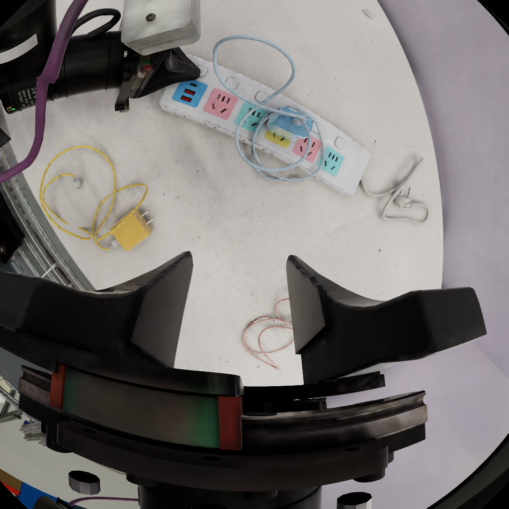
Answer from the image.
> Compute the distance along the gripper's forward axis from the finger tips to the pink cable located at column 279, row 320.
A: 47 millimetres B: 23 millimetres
A
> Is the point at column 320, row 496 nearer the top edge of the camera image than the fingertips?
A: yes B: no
B
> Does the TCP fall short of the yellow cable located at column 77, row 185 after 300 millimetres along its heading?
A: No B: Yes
A
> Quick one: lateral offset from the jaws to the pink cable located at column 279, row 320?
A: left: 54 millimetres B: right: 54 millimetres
B
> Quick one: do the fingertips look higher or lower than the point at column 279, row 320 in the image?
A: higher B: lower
A
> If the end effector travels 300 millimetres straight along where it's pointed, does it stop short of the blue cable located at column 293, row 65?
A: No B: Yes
A
